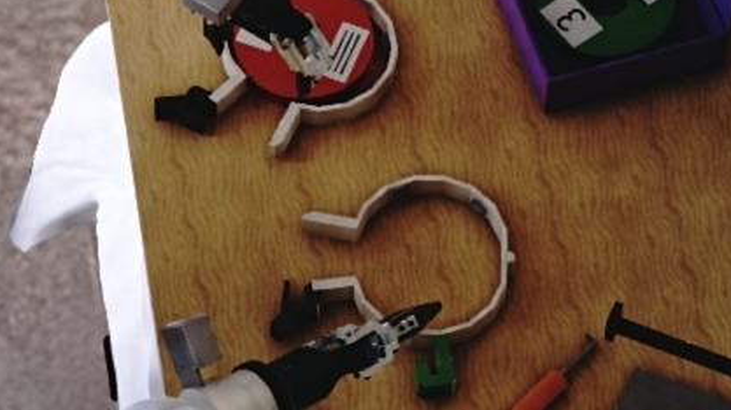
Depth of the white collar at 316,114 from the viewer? 4.73 meters
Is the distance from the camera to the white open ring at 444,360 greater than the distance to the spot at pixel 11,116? no
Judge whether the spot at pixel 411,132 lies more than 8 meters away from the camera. no
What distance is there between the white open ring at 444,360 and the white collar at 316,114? 0.28 meters
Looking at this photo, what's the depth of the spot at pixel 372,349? 4.42 meters
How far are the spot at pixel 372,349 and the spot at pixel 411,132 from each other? 0.38 meters
